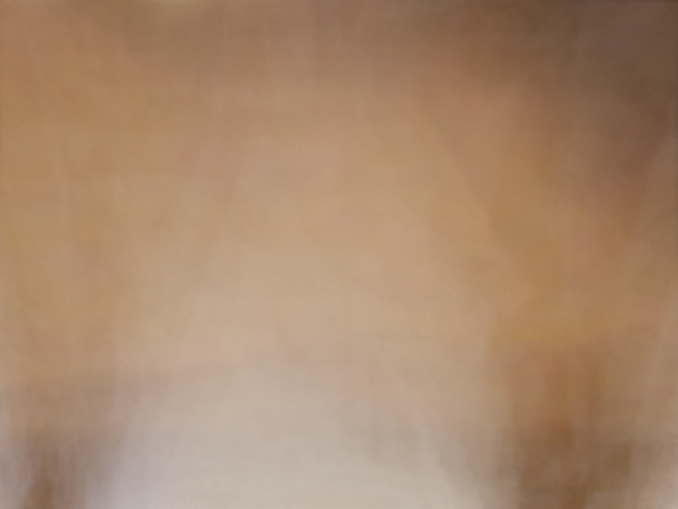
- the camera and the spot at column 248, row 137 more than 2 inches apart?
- no
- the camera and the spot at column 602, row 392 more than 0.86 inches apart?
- yes
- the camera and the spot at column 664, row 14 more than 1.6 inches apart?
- no
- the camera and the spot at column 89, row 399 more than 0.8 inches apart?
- yes
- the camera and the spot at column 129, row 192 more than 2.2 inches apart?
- no
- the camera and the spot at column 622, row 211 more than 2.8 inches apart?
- no
